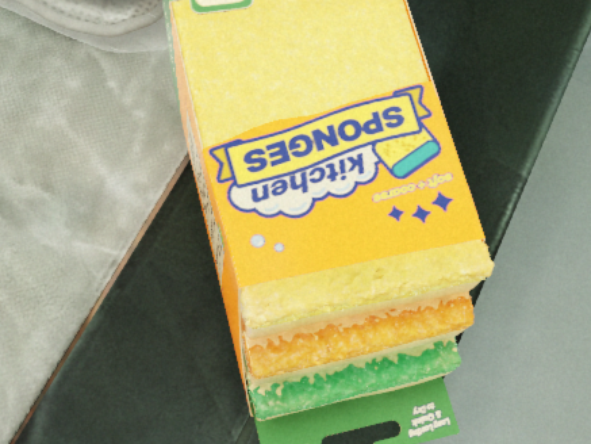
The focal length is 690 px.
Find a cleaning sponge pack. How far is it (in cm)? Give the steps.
Location: (319, 52)
Endpoints: (203, 214), (456, 154)
Apparent size = sqrt((456 - 203)^2 + (214 - 154)^2) = 260 px
Actual size: about 7.7 cm
Depth = focal length * actual size / apparent size = 690 * 7.7 / 260 = 20.4 cm
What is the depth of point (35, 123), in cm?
25.8
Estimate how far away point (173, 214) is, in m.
0.253
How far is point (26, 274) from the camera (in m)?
0.242
